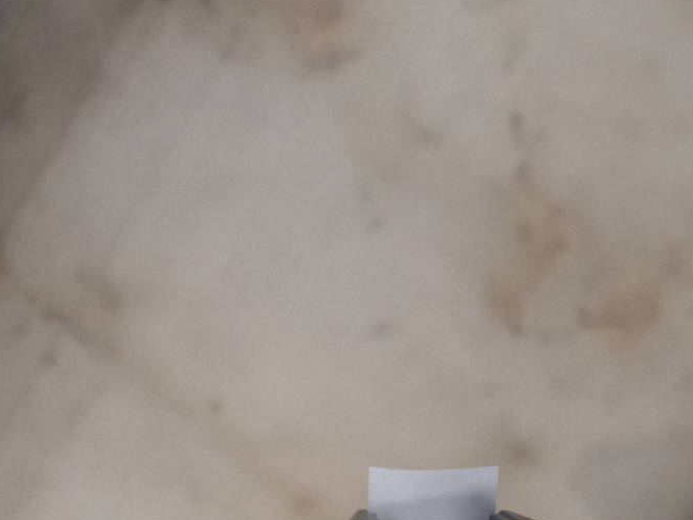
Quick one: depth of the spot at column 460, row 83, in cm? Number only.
16.2

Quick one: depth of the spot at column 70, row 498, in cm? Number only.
16.7

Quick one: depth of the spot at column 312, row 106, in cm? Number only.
16.1

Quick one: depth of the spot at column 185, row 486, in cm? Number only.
16.8

